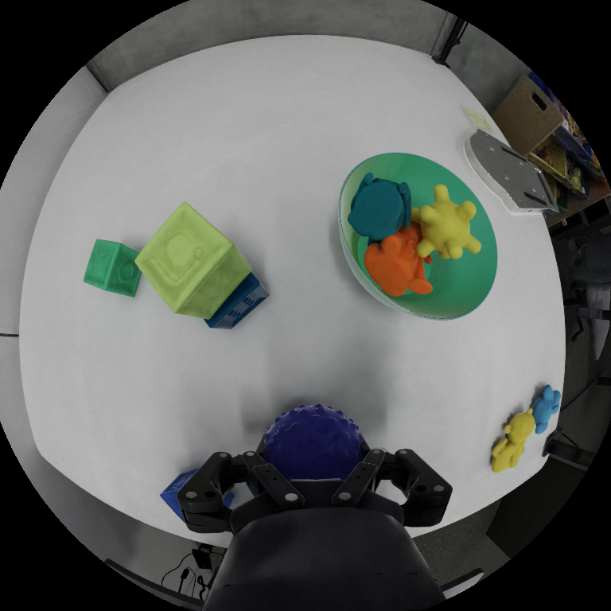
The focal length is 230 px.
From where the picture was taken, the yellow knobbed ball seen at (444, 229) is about 15.3 cm away.
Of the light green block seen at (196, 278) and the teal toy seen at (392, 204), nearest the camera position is the light green block.
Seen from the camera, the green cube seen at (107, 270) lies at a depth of 17.6 cm.
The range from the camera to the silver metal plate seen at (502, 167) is 23.3 cm.
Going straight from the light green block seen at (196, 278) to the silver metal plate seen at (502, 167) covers 48.2 cm.
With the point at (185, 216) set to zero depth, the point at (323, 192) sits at 11.6 cm.
